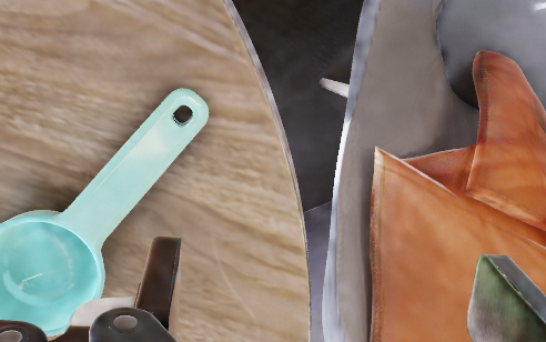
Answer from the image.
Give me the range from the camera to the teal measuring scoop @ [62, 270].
It's about 13.7 in away.
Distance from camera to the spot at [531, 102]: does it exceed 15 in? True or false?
True.
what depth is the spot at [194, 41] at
That's 12.0 in.
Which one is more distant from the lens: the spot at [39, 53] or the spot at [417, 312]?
The spot at [417, 312] is the more distant one.
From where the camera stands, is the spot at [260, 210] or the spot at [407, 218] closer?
The spot at [260, 210] is in front.
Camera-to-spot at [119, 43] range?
It's about 12.0 in away.
